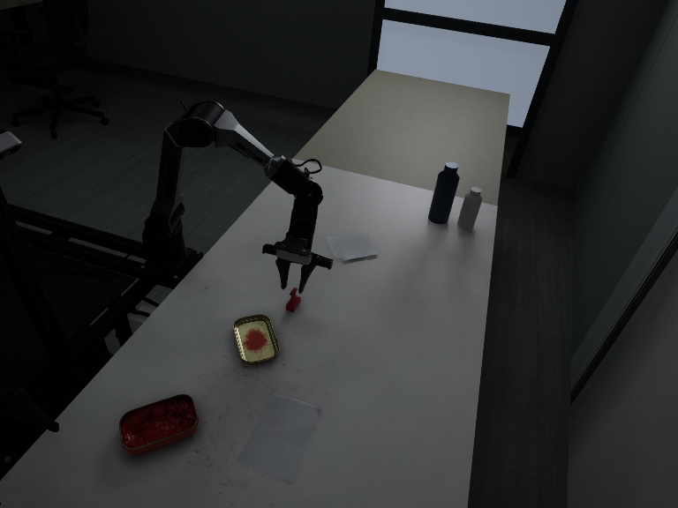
1. Which one is closer up, the tin lid near (254, 338) or the flask near (443, 197)? Format: JSON
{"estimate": "tin lid"}
2. Not the pixel distance, the real one: how far is the paper near (276, 441) from the spot at (121, 492) (metres)? Format: JSON
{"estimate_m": 0.265}
3. Estimate how far from the lens the red tin near (134, 423) is. Use metres. Format: JSON
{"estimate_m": 0.852}
4. How far off is the spot at (368, 362) from whoever took this picture (metres)? Format: JSON
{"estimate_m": 1.016}
5. I'd like to know how much farther the spot at (641, 140) is than the spot at (239, 227) from where the camera is. Use metres. Format: JSON
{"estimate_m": 0.713}
6. What's the camera depth reading for the paper near (276, 441) (metres)? Format: JSON
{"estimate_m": 0.859}
7. Can you tell me which is farther away, the spot at (569, 330) or the spot at (63, 490)? Format: JSON
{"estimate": "spot at (569, 330)"}
8. the spot at (121, 492) vs the spot at (473, 485), which is further away
Format: JSON
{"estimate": "spot at (473, 485)"}
